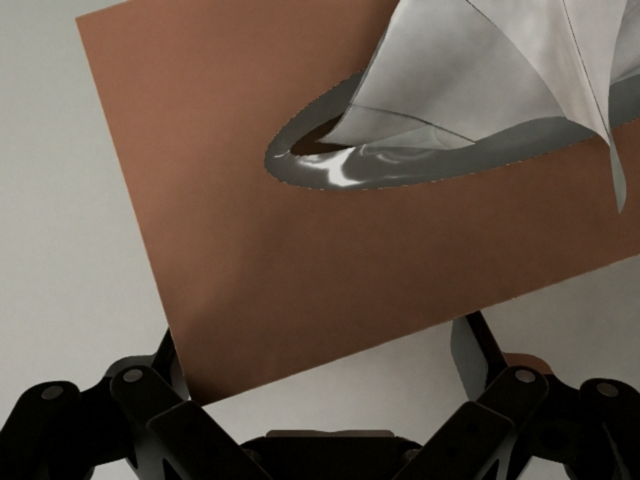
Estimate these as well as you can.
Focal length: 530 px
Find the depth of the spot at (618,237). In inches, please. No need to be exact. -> Approx. 6 inches
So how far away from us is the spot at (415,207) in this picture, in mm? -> Approx. 146 millimetres
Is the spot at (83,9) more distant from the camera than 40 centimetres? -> No
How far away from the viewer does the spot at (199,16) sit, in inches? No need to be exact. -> Approx. 6 inches
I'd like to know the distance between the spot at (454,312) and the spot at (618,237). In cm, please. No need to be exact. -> Approx. 5 centimetres
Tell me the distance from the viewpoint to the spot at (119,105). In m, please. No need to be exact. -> Approx. 0.15 metres
